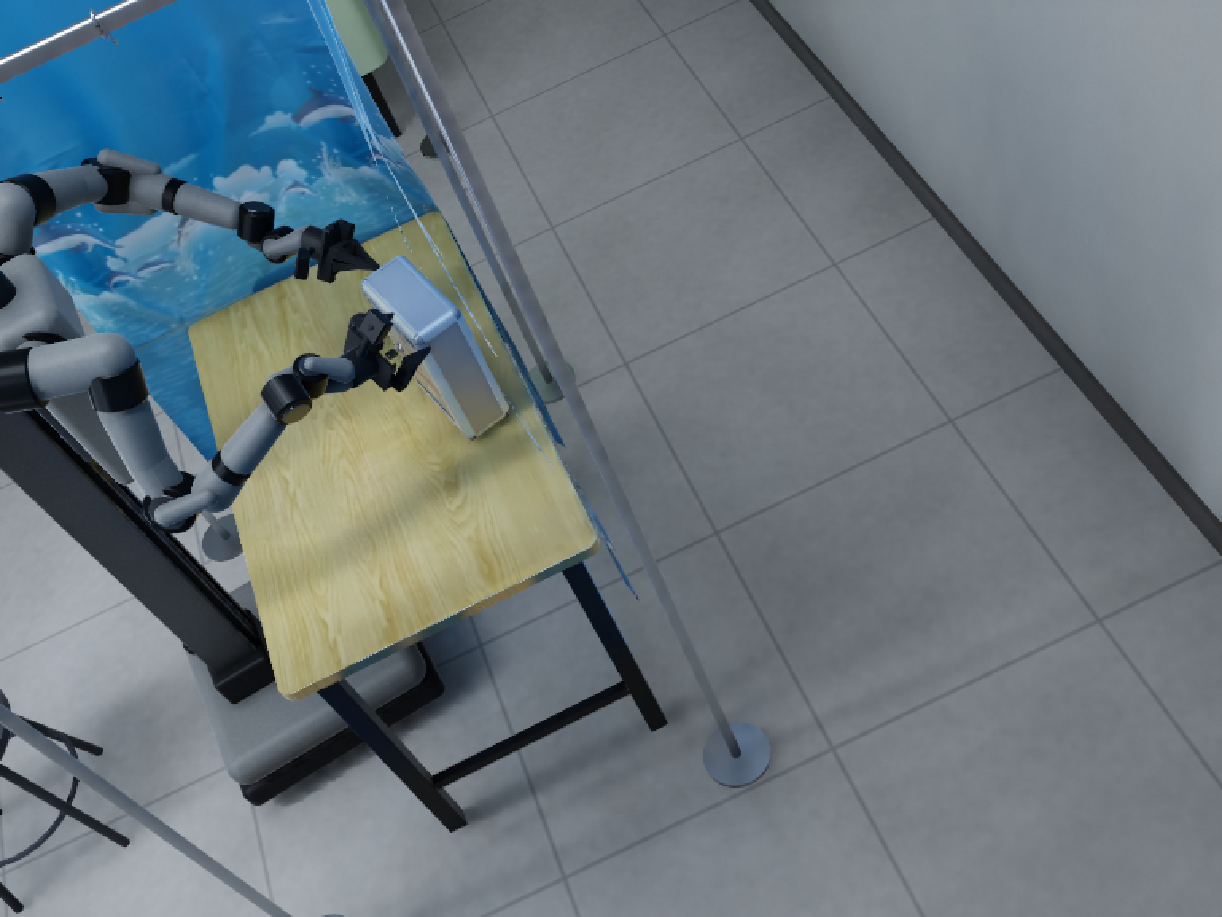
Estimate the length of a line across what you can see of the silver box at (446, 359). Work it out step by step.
Physical size: about 34.7 cm
Edge pixels: (388, 261), (487, 429)
Size in the image = sqrt((487 - 388)^2 + (429 - 261)^2) = 195 px
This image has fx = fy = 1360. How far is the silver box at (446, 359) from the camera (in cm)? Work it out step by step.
Depth = focal length * physical size / size in the image = 1360 * 34.7 / 195 = 242.0 cm
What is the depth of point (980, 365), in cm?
321.9
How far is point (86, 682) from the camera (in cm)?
337.1
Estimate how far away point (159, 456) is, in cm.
218.4
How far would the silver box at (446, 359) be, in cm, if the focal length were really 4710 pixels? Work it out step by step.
Depth = focal length * physical size / size in the image = 4710 * 34.7 / 195 = 838.1 cm
